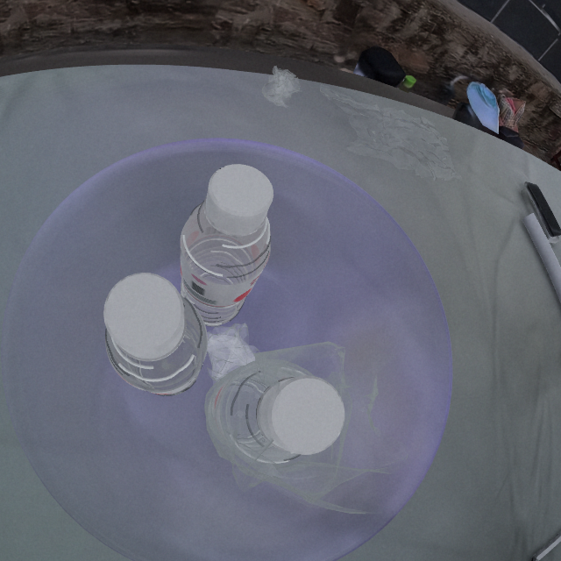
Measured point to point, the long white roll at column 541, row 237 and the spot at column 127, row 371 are 0.759 metres apart.
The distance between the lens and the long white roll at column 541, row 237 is 0.521 metres.
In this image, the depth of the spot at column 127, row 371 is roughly 0.138 metres.
